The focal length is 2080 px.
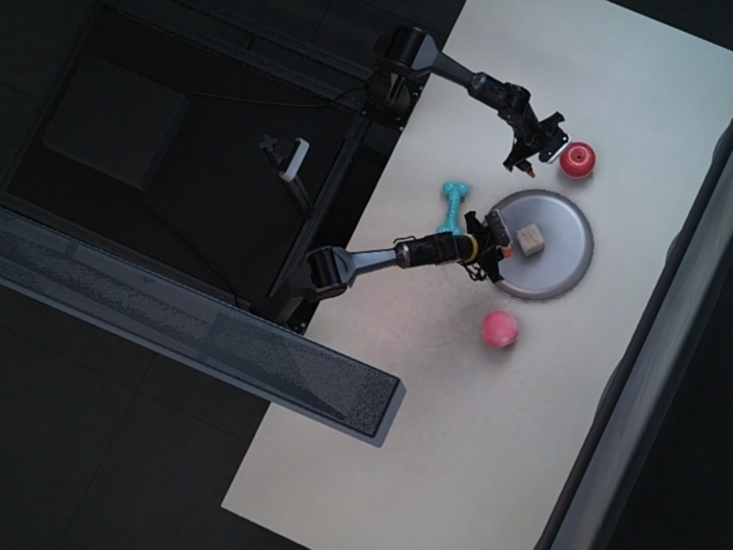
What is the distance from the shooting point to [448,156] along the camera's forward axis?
4.676 metres

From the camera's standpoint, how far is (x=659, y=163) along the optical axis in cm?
461.4

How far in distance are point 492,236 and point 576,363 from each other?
1.245ft

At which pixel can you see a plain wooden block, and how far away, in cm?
(529, 234), 454.2 cm

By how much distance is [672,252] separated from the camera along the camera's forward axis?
332.1cm

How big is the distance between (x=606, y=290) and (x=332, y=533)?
0.798 m

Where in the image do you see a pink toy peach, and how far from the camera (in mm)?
[498,330], 4491 mm

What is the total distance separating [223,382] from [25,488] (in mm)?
582

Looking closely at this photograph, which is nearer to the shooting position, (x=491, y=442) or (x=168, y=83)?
(x=491, y=442)

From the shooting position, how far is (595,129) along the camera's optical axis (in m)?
4.650

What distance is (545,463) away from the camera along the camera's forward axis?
448.8 cm

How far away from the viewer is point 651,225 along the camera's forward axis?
458.3cm

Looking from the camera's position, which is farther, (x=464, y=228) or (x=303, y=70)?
(x=303, y=70)

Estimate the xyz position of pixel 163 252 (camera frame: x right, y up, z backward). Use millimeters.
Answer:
(-459, 51, -4713)

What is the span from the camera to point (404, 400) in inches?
179.43

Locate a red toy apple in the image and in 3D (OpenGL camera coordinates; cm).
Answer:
(577, 158), at (46.5, 25.5, -457.3)

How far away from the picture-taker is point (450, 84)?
4715mm

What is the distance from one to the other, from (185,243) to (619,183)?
3.228 ft

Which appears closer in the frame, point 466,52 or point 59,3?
point 466,52

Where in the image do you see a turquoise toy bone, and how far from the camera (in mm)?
(462, 190), 4623 mm

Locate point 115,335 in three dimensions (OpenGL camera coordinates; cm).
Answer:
(-65.9, -15.9, -545.5)
